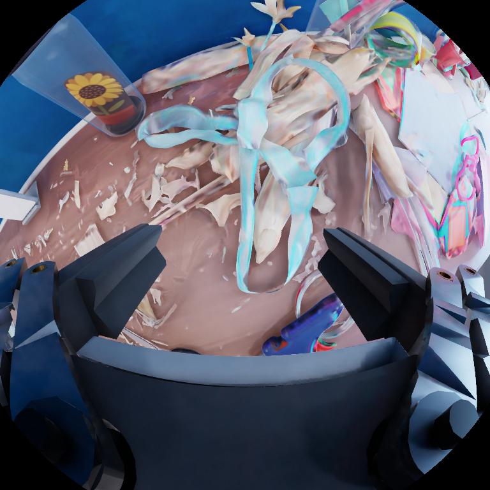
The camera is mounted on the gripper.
(1) After a 0.04 m push forward along its pointing axis, is the end effector still shy of the cream folded strip near x=375, y=142?
Solution: yes
(2) In order to align with the husk scrap near x=219, y=212, should the arm translate left or right?
Solution: left
(3) Is the light blue ribbon near x=284, y=166 at a distance of less than 0.2 m from the tips of the gripper fingers?
Solution: yes
(4) Determine if the cream folded strip near x=375, y=142 is positioned left of the end effector.
Solution: no
